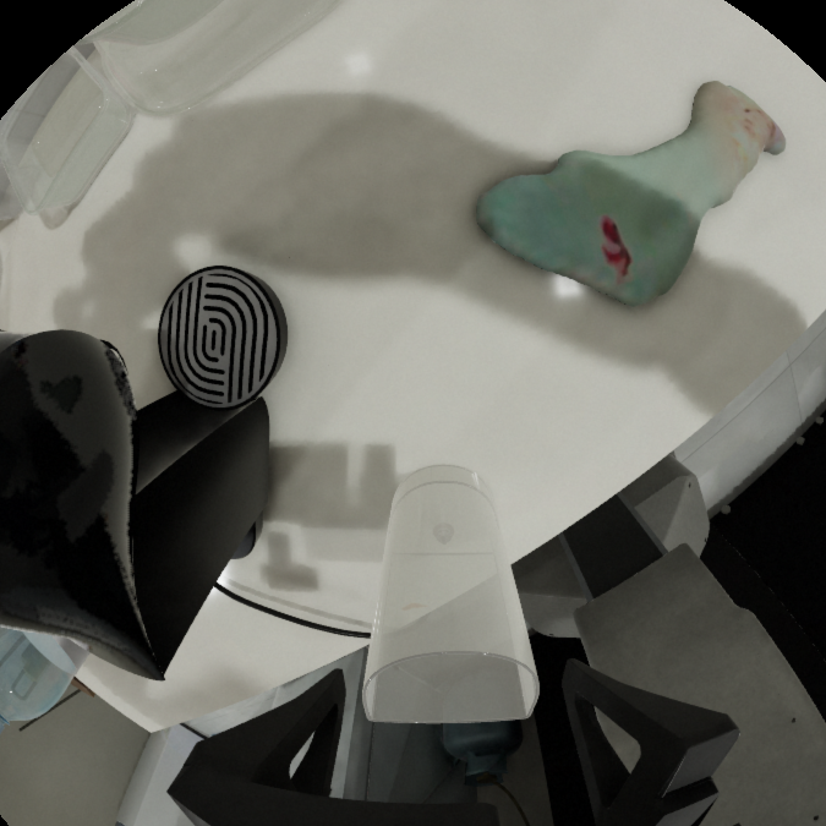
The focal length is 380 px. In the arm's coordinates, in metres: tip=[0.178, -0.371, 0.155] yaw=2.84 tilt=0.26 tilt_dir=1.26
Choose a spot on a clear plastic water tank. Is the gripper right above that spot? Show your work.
Clear plastic water tank: pixel (448, 633)
Spot straight below the gripper: (444, 485)
Offset right in the picture ≈ -0.002 m
Offset up in the picture ≈ 0.004 m
Picture right, in the arm's axes = (cos(yaw), sin(yaw)) = (cos(2.84), sin(2.84)) = (-0.955, 0.297)
Picture up, in the arm's axes = (-sin(yaw), cos(yaw)) = (-0.297, -0.955)
Move = offset right × picture right + offset up × picture up = -0.002 × (-0.955, 0.297) + 0.004 × (-0.297, -0.955) = (0.001, -0.004) m
Target = tip + move = (0.178, -0.371) + (0.001, -0.004) = (0.179, -0.375) m
Length of the move = √(0.001² + (-0.004)²) = 0.004 m
Lined up (within 0.02 m)? 0.004 < 0.02, so yes
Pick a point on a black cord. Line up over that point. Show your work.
Black cord: pixel (277, 613)
Spot straight below the gripper: (444, 485)
Offset right in the picture ≈ -0.164 m
Offset up in the picture ≈ -0.150 m
Picture right, in the arm's axes = (cos(yaw), sin(yaw)) = (cos(2.84), sin(2.84)) = (-0.955, 0.297)
Picture up, in the arm's axes = (-sin(yaw), cos(yaw)) = (-0.297, -0.955)
Move = offset right × picture right + offset up × picture up = -0.164 × (-0.955, 0.297) + (-0.150) × (-0.297, -0.955) = (0.201, 0.095) m
Target = tip + move = (0.178, -0.371) + (0.201, 0.095) = (0.379, -0.276) m
Length of the move = √(0.201² + 0.095²) = 0.222 m
Lined up before moving (within 0.02 m)? 0.222 ≥ 0.02, so no
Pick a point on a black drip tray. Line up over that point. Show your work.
Black drip tray: pixel (223, 327)
Spot straight below the gripper: (444, 485)
Offset right in the picture ≈ -0.171 m
Offset up in the picture ≈ 0.121 m
Picture right, in the arm's axes = (cos(yaw), sin(yaw)) = (cos(2.84), sin(2.84)) = (-0.955, 0.297)
Picture up, in the arm's axes = (-sin(yaw), cos(yaw)) = (-0.297, -0.955)
Move = offset right × picture right + offset up × picture up = -0.171 × (-0.955, 0.297) + 0.121 × (-0.297, -0.955) = (0.127, -0.166) m
Target = tip + move = (0.178, -0.371) + (0.127, -0.166) = (0.305, -0.537) m
Length of the move = √(0.127² + (-0.166)²) = 0.209 m
Lined up before moving (within 0.02 m)? 0.209 ≥ 0.02, so no
